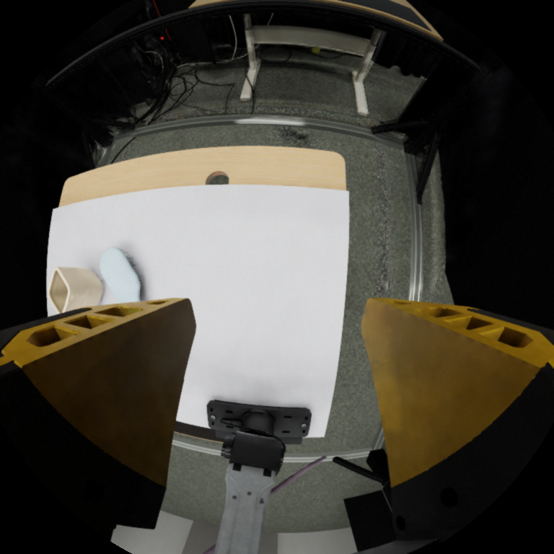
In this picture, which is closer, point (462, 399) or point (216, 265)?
point (462, 399)

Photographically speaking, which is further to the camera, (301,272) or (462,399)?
(301,272)

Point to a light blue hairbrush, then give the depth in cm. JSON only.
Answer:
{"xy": [124, 281], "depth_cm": 32.3}

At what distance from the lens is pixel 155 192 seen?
14.23 inches

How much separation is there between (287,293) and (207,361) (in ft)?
0.644

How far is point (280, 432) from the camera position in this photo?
0.344m

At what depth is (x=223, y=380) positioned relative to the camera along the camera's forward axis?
14.36 inches

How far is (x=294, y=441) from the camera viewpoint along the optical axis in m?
0.353

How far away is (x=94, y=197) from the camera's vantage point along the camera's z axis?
38.3 cm

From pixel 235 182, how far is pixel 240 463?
0.455 meters

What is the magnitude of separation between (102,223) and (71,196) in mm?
227

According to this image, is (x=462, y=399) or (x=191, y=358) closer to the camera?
(x=462, y=399)

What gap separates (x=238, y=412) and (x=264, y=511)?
212 mm

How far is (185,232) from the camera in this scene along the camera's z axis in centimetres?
36.2

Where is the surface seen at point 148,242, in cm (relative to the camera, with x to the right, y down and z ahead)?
(-25.0, -6.8, 36.4)

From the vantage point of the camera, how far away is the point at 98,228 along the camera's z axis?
36.5 centimetres

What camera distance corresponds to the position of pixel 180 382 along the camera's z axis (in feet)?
0.199

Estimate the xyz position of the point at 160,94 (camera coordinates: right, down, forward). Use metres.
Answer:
(-0.845, -1.327, 0.996)
